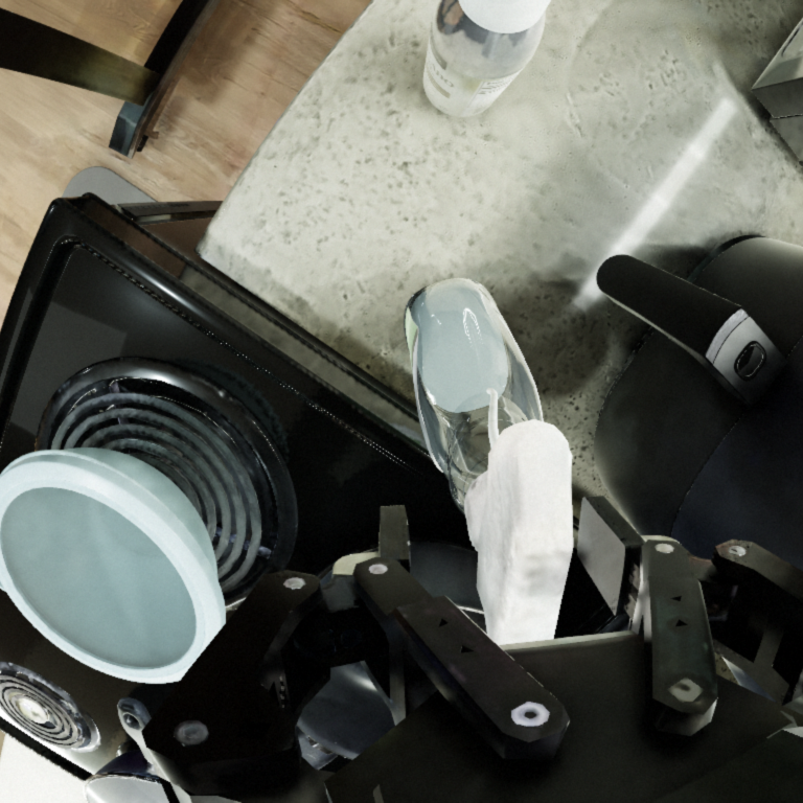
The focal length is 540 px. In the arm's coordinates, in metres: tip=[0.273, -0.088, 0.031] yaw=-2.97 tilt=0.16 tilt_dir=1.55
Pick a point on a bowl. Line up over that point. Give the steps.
Bowl: at (184, 506)
Going straight down, the gripper lands at: (489, 519)
Offset right in the image ≈ -0.166 m
Offset up in the image ≈ -0.073 m (measured parallel to the ground, though from here the point appears above the landing spot)
Image right, in the arm's axes = (cos(yaw), sin(yaw)) = (cos(-2.97), sin(-2.97)) = (-0.985, -0.171)
Image up, in the arm's axes = (-sin(yaw), cos(yaw)) = (0.171, -0.985)
Move = offset right · image right + offset up · image up = -0.166 · (-0.985, -0.171) + (-0.073) · (0.171, -0.985) = (0.151, 0.100) m
Goal = tip + move = (0.273, -0.088) + (0.151, 0.100) = (0.424, 0.012) m
Length of the move = √(0.151² + 0.100²) = 0.181 m
Lined up before the move (within 0.02 m)? 0.181 ≥ 0.02, so no
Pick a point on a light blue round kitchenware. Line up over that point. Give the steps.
Light blue round kitchenware: at (112, 534)
Going straight down, the gripper lands at: (489, 519)
Offset right in the image ≈ -0.200 m
Offset up in the image ≈ -0.072 m
Image right, in the arm's axes = (cos(yaw), sin(yaw)) = (cos(-2.97), sin(-2.97)) = (-0.985, -0.171)
Image up, in the arm's axes = (-sin(yaw), cos(yaw)) = (0.171, -0.985)
Move = offset right · image right + offset up · image up = -0.200 · (-0.985, -0.171) + (-0.072) · (0.171, -0.985) = (0.185, 0.105) m
Goal = tip + move = (0.273, -0.088) + (0.185, 0.105) = (0.458, 0.017) m
Length of the move = √(0.185² + 0.105²) = 0.213 m
Lined up before the move (within 0.02 m)? 0.213 ≥ 0.02, so no
